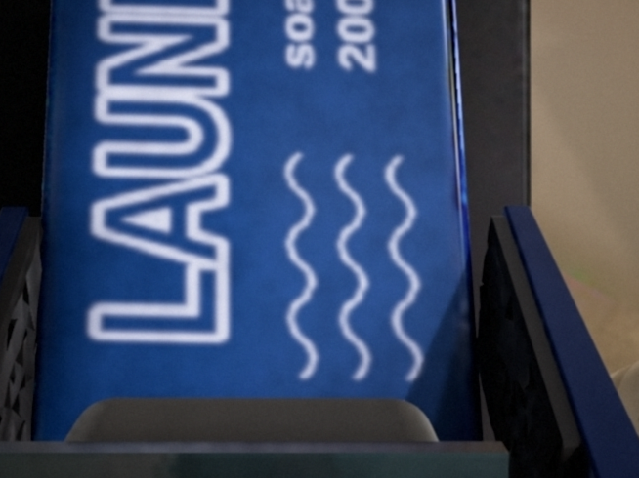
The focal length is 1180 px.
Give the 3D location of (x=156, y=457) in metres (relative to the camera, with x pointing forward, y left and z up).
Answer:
(0.060, 0.008, -0.011)

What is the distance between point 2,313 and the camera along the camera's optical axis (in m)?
0.145

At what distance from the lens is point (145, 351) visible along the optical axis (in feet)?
0.529

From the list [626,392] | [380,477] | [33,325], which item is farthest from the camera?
[626,392]

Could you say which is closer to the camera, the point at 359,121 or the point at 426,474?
the point at 426,474

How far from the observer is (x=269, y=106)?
0.173 metres

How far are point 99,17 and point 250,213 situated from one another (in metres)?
0.038

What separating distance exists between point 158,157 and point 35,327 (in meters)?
0.030

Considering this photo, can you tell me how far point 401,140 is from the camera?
6.80 inches

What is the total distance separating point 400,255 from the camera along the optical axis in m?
0.168

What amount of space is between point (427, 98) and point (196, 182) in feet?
0.120

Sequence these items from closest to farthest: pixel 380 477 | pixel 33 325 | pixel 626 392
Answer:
pixel 380 477
pixel 33 325
pixel 626 392

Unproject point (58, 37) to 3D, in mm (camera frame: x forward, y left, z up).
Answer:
(174, 39, 30)

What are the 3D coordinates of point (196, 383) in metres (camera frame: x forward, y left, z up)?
(0.160, 0.017, -0.020)

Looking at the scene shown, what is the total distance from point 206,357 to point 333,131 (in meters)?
0.038

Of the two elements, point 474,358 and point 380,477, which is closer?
point 380,477

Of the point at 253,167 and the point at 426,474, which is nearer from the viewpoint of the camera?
the point at 426,474

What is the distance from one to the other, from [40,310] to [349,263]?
0.143ft

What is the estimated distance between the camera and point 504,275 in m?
0.158

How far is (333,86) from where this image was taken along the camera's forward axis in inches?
6.88

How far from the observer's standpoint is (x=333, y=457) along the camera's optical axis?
6.1cm

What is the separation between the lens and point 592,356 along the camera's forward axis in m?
0.139
